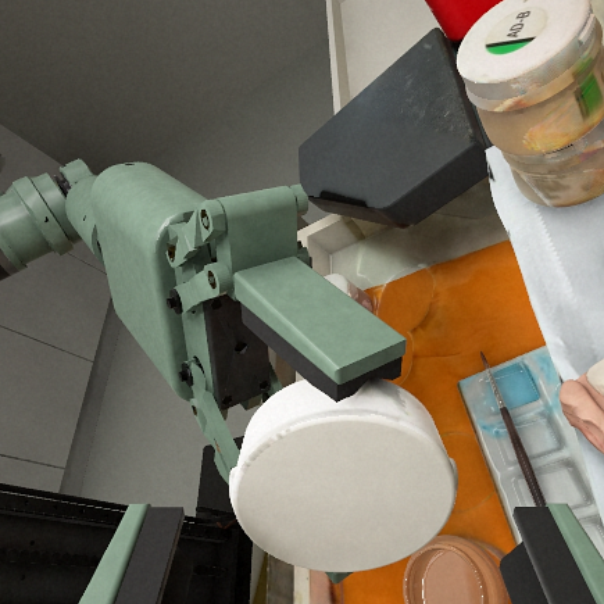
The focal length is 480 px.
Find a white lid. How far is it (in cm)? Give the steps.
Position in the image: (393, 456)
Opposite edges: (230, 474), (457, 474)
Apparent size = 457 - 230 = 227 px
Physical size: about 5.7 cm
Distance from the camera = focal length * physical size / apparent size = 480 * 5.7 / 227 = 12.1 cm
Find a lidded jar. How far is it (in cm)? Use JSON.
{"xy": [540, 132], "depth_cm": 22.8}
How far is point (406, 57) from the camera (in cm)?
48.8
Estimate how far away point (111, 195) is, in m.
0.232
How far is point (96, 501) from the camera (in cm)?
78.9
